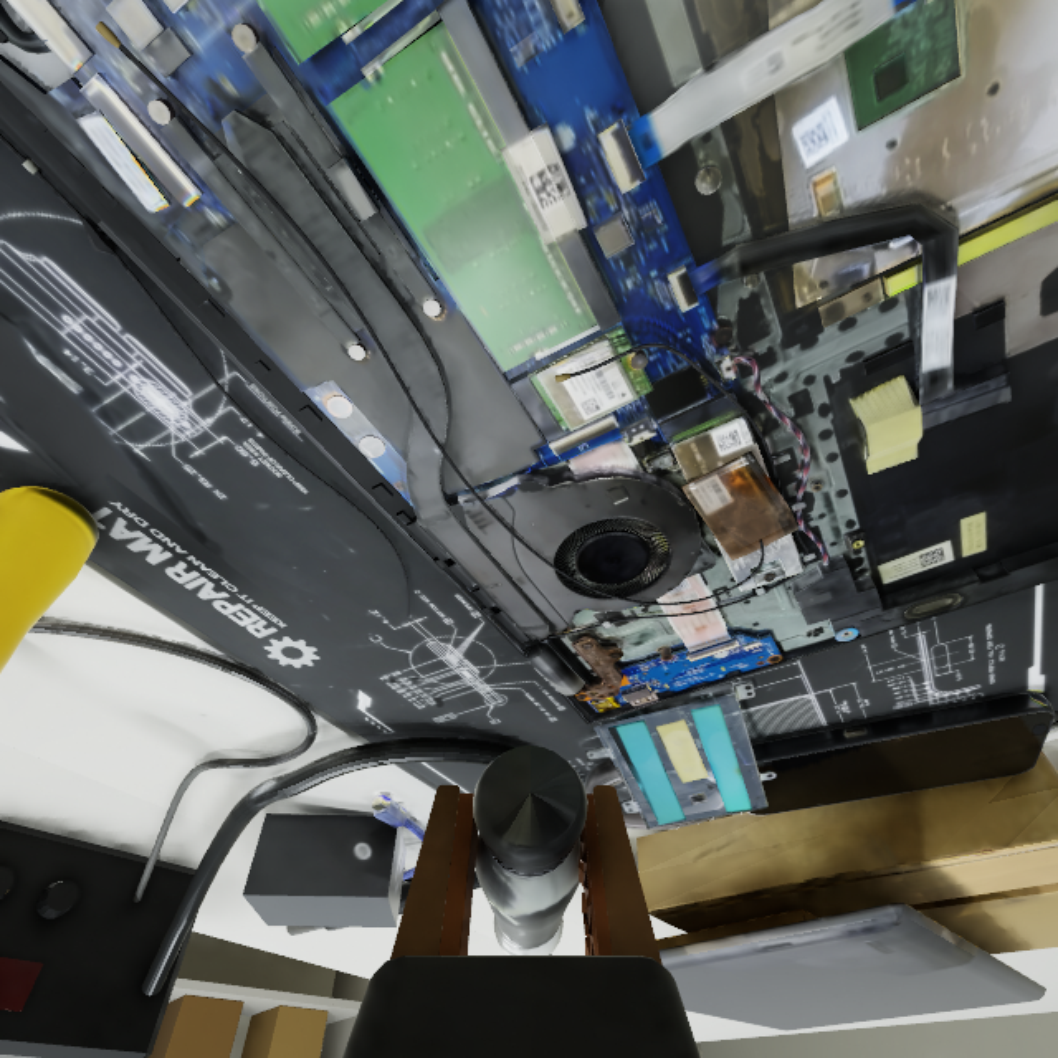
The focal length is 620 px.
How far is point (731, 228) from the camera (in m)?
0.151
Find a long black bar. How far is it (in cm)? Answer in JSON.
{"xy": [903, 751], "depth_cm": 33.7}
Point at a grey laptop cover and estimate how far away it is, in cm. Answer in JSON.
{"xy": [905, 951], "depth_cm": 36.0}
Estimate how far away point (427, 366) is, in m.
0.168
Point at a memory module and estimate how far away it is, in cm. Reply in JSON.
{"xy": [483, 227], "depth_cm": 14.4}
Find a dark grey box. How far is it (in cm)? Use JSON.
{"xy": [314, 878], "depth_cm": 39.8}
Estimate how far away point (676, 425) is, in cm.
18.4
